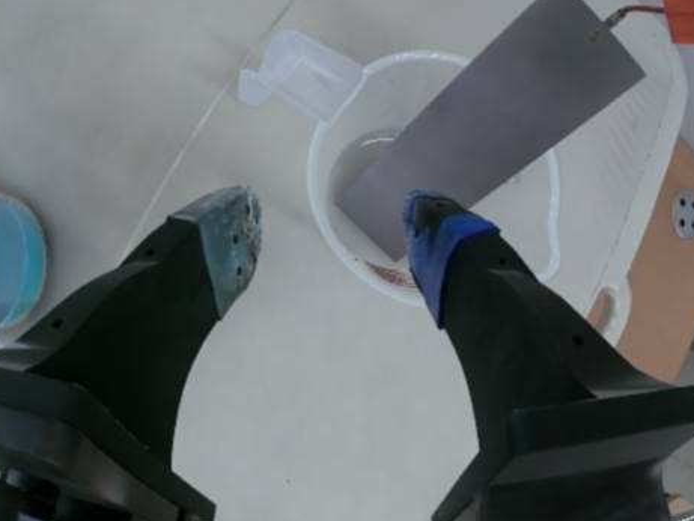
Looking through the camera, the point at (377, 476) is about 231 mm away.
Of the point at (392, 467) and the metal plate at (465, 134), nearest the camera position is the metal plate at (465, 134).
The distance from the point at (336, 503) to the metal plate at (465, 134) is 210 mm.
